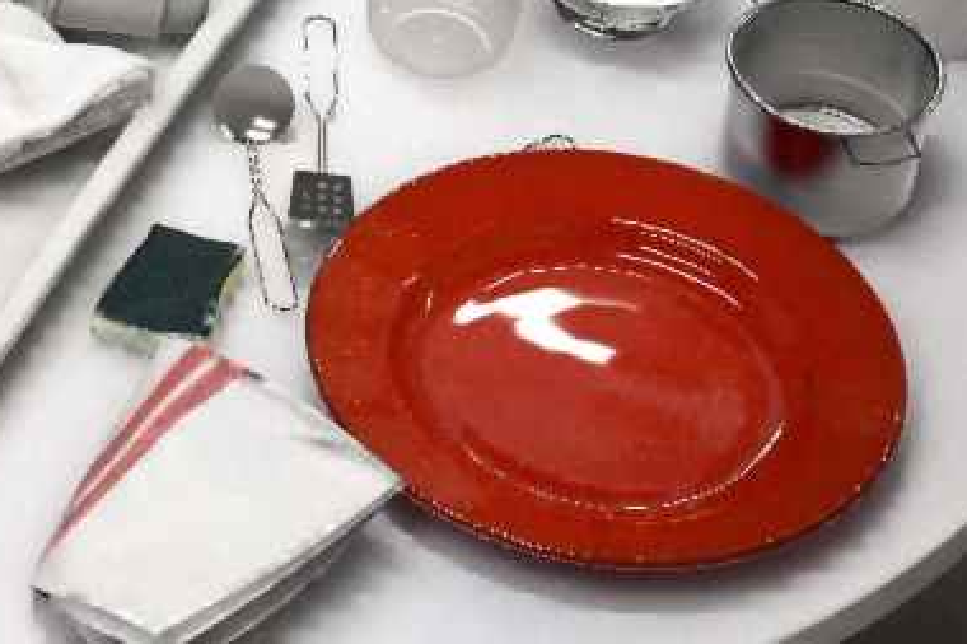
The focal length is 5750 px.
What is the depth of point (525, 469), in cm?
241.9
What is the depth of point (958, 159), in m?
2.603
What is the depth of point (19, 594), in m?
2.340
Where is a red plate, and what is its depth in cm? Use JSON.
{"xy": [665, 306], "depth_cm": 250.5}
